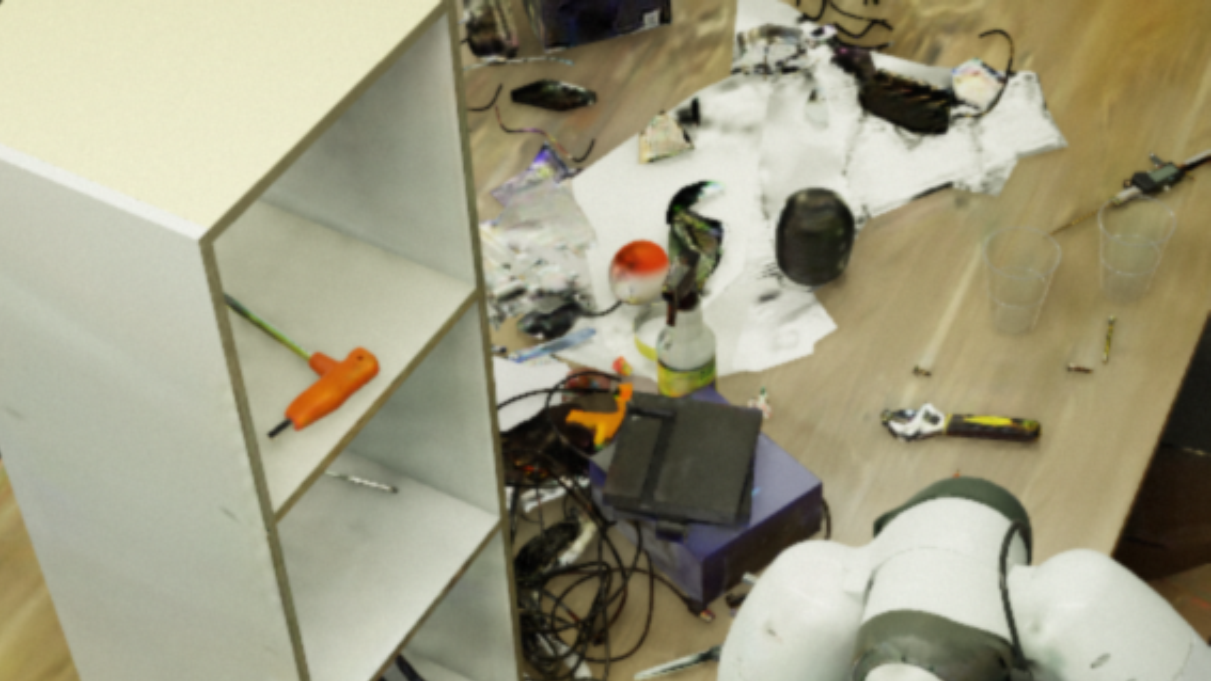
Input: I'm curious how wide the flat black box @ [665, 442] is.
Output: 0.15 m
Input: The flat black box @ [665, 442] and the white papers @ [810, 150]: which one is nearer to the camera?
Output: The flat black box
